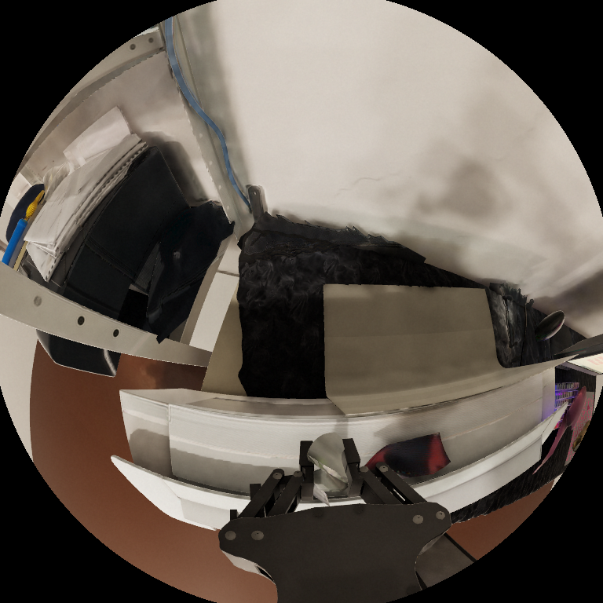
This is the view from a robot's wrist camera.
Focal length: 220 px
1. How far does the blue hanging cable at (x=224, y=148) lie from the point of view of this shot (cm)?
The blue hanging cable at (x=224, y=148) sits 23.7 centimetres from the camera.
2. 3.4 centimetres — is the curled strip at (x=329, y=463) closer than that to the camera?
No.
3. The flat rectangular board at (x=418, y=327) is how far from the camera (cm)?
Looking through the camera, the flat rectangular board at (x=418, y=327) is about 31.5 centimetres away.
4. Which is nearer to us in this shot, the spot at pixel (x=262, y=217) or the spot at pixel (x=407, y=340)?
Of the spot at pixel (x=262, y=217) and the spot at pixel (x=407, y=340), the lower depth value goes to the spot at pixel (x=407, y=340).
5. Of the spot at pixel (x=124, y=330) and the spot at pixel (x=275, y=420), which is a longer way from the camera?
Comparing the spot at pixel (x=275, y=420) and the spot at pixel (x=124, y=330), the more distant object is the spot at pixel (x=124, y=330).
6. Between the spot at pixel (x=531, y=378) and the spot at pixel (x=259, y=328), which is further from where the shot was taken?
As for the spot at pixel (x=259, y=328) and the spot at pixel (x=531, y=378), the farther away is the spot at pixel (x=259, y=328).
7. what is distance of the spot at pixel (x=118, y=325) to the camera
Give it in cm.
The estimated depth of the spot at pixel (x=118, y=325) from the camera is 16.9 centimetres.
